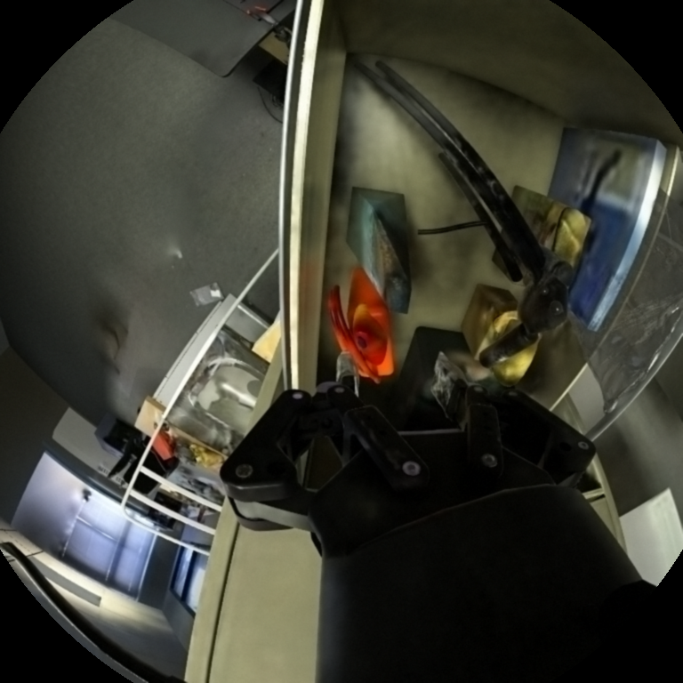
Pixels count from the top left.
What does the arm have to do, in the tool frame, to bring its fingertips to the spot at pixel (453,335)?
right: 13.7 cm, then down: 4.9 cm, then forward: 22.1 cm
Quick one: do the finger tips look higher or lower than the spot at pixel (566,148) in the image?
lower
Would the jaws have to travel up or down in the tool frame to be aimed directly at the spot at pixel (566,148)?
up
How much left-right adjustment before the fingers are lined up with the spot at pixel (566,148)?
right: 25.1 cm
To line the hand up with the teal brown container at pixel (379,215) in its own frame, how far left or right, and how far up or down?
left: 0.3 cm, then up: 10.4 cm
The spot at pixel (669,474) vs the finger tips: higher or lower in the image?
lower
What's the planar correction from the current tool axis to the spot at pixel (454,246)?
right: 11.7 cm, then up: 8.6 cm
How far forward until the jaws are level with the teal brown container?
6.9 cm
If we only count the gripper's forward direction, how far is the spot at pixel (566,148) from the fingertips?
11.1 cm
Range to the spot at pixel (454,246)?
33.5 cm
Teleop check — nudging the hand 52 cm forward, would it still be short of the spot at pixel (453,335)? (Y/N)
N
